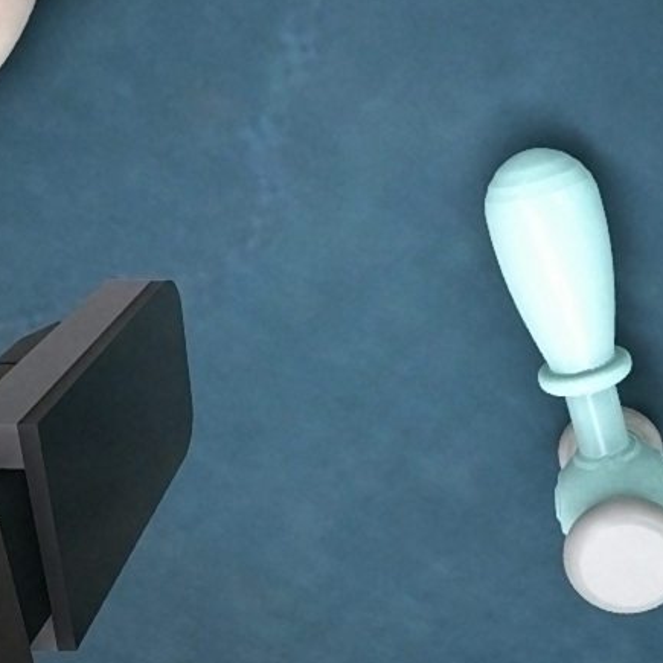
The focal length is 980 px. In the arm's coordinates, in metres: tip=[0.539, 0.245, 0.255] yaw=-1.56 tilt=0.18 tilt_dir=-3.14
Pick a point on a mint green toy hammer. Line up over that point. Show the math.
Mint green toy hammer: pixel (642, 490)
Spot straight below the gripper: (479, 1)
Gap right in the picture: about 0.046 m
Gap up in the picture: about -0.124 m
Picture right, in the arm's axes = (cos(yaw), sin(yaw)) = (cos(-1.56), sin(-1.56)) = (0.011, -1.000)
Picture up, in the arm's axes = (-sin(yaw), cos(yaw)) = (1.000, 0.011)
Move = gap right * picture right + gap up * picture up = 0.046 * (0.011, -1.000) + (-0.124) * (1.000, 0.011) = (-0.123, -0.047) m
New position = tip + move = (0.539, 0.245) + (-0.123, -0.047) = (0.416, 0.198) m
Length of the move = sqrt((-0.123)^2 + (-0.047)^2) = 0.132 m
Lined up already (within 0.02 m)? 0.132 >= 0.02, so no
